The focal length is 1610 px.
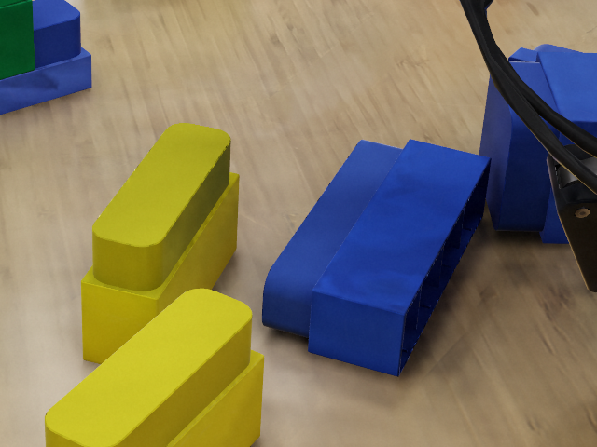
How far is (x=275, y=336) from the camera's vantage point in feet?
2.114

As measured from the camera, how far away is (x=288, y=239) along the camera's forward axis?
70.2cm

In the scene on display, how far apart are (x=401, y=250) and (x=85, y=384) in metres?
0.170

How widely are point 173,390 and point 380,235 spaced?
15.8 centimetres

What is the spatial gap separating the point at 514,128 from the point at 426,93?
14.5 centimetres

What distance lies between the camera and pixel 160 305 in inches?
23.72

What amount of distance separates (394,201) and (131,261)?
0.131m

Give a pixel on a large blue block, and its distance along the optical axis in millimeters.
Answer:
(399, 205), 672 millimeters

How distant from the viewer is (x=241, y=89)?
0.812 meters

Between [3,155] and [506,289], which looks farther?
[3,155]

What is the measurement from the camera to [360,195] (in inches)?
26.76

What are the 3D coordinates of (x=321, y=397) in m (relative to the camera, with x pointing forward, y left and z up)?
(0.615, -0.009, -0.066)

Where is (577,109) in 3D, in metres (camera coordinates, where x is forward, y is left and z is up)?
(0.683, -0.118, 0.048)

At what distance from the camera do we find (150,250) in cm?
59.1

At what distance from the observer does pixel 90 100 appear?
79.5 cm

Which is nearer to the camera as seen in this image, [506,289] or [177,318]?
[177,318]

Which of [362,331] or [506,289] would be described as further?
[506,289]

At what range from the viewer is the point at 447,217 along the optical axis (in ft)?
2.185
